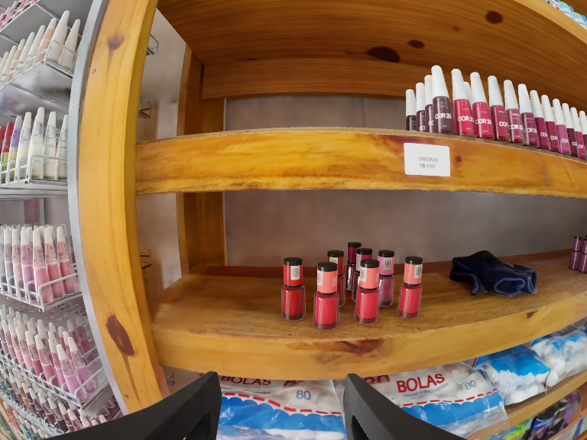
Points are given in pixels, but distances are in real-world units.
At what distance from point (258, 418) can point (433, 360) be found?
22.4 cm

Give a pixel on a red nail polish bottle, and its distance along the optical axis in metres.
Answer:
[330,305], 0.270 metres

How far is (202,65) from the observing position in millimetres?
531

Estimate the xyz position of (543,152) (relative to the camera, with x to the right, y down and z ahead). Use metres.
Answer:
(0.326, -0.088, 0.229)

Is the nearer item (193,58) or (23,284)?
(23,284)

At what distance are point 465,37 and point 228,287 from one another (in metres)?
0.636

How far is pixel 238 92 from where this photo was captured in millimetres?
531

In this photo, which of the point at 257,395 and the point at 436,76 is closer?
the point at 436,76

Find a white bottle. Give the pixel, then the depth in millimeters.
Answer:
(63, 146), 246 millimeters

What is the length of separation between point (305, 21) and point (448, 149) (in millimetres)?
341

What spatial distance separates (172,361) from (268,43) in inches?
22.27

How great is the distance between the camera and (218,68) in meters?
0.527

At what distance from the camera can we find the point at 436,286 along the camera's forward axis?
0.385 meters

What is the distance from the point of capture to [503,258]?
0.515m

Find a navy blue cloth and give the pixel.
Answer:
(503, 279)

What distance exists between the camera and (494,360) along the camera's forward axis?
32.2cm

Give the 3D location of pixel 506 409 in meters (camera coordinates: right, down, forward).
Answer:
(0.377, 0.335, 0.276)

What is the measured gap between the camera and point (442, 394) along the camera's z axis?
0.996 ft

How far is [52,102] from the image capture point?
28.4cm
